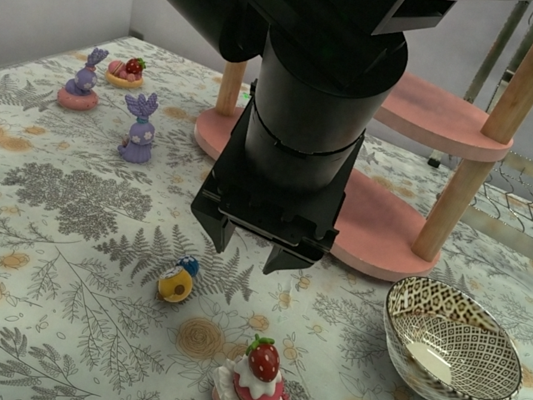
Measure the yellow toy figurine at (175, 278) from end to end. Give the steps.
Physical size ≈ 4.7 cm
Endpoints: (167, 300), (186, 254)
Size in the image = √((186 − 167)² + (300 − 254)²) = 50 px
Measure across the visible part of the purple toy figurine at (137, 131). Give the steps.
Physical size ≈ 9.0 cm
Endpoints: (133, 163), (143, 93)
Size in the image = √((143 − 133)² + (163 − 93)²) = 71 px
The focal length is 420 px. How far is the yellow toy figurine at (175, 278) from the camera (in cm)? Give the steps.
Distance = focal length × physical size ÷ size in the image = 420 × 4.7 ÷ 50 = 39.5 cm
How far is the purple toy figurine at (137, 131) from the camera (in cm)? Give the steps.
Distance = focal length × physical size ÷ size in the image = 420 × 9.0 ÷ 71 = 53.2 cm
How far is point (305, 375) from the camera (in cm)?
36.1
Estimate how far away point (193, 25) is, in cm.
19.5
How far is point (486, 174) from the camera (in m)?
0.444
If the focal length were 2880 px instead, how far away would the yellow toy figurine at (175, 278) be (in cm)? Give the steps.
Distance = focal length × physical size ÷ size in the image = 2880 × 4.7 ÷ 50 = 270.7 cm
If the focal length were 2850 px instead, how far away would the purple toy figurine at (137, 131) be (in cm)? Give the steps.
Distance = focal length × physical size ÷ size in the image = 2850 × 9.0 ÷ 71 = 361.3 cm
